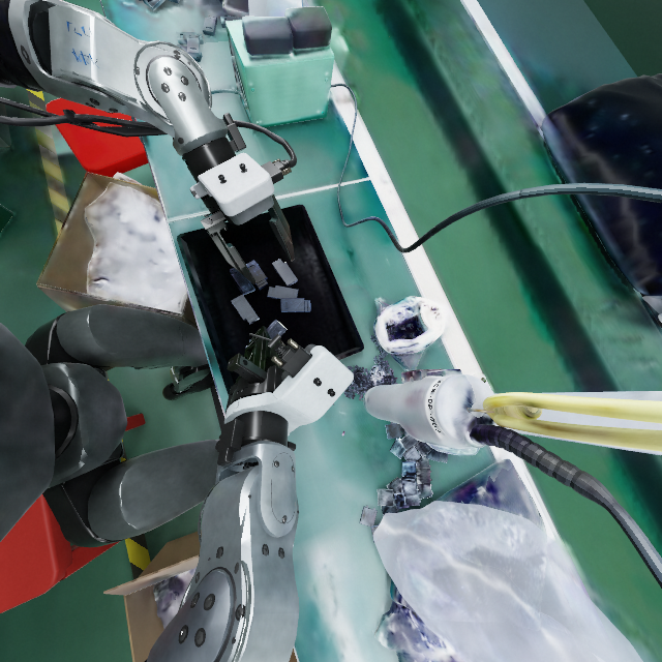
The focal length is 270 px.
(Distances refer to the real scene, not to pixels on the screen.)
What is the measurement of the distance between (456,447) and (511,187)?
0.583m

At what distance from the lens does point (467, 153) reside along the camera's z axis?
51.7 cm

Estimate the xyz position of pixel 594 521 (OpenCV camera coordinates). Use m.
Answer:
(0.383, 0.278, 0.389)

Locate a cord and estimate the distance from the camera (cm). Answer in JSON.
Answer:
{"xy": [601, 495], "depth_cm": 7.7}

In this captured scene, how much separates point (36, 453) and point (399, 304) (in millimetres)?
386

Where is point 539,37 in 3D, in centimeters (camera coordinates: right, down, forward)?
(48.9, -68.8, 62.8)

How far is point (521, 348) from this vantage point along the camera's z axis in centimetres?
43.7

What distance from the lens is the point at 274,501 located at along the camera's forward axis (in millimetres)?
175

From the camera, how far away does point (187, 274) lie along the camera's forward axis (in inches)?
14.92

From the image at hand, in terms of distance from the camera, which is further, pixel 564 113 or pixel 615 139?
pixel 564 113

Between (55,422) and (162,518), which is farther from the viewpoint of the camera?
(162,518)

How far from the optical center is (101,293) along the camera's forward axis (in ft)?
2.338

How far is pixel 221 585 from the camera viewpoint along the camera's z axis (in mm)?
142

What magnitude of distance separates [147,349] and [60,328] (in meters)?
0.104

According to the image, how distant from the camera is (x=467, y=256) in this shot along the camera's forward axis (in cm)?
46.2

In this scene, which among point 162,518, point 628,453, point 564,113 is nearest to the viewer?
point 162,518

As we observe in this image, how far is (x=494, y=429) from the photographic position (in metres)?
0.108

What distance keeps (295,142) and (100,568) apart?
1329 mm
